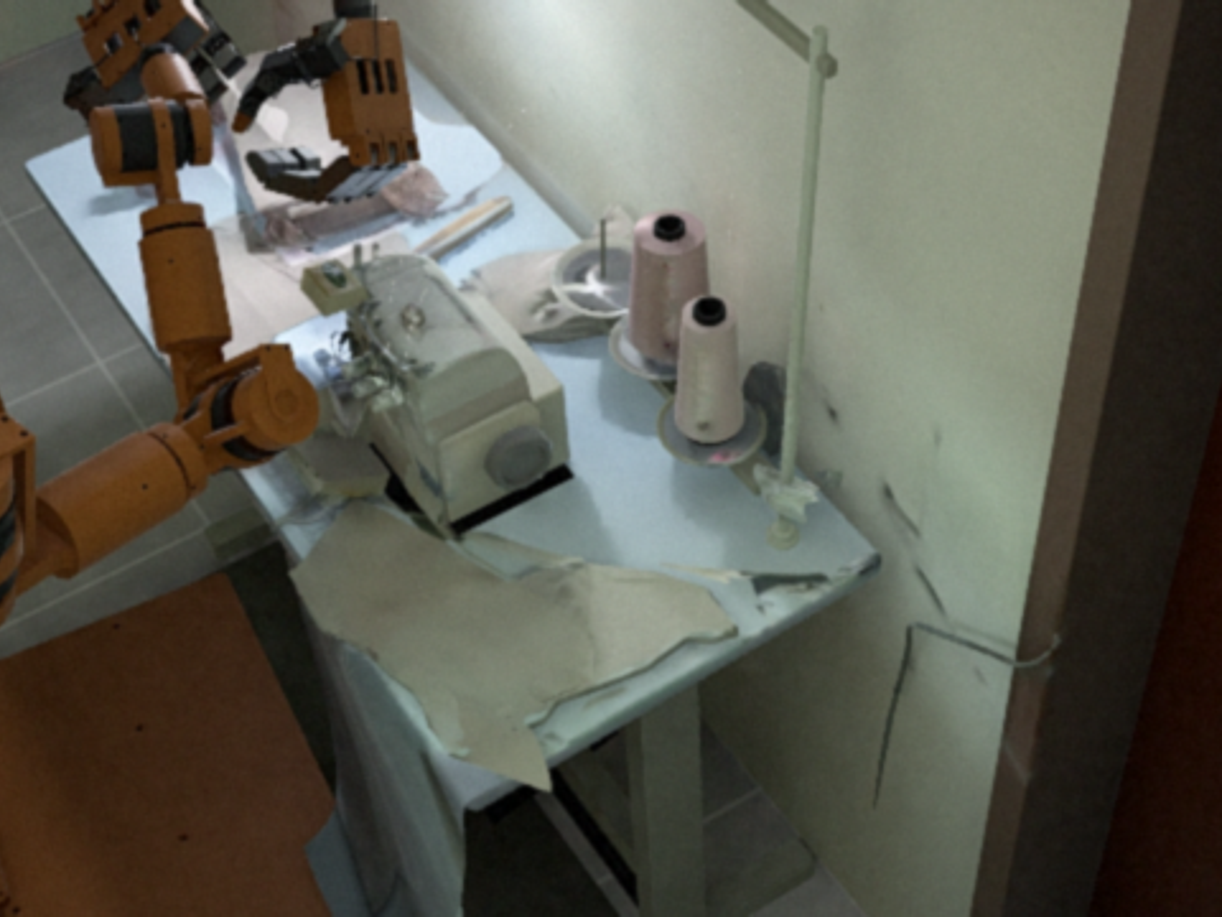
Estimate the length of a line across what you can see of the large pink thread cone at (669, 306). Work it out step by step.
Real size: about 17.3 cm
Opposite edges: (669, 208), (669, 361)
Size in pixels = 361 - 208 = 153 px
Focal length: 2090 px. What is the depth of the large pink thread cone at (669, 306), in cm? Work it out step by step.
Distance = focal length * real size / size in pixels = 2090 * 17.3 / 153 = 236.3 cm
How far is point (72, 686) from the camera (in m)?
2.79
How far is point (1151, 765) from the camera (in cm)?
230.8
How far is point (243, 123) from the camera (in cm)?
227.2
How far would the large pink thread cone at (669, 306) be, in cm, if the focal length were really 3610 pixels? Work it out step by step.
Distance = focal length * real size / size in pixels = 3610 * 17.3 / 153 = 408.2 cm
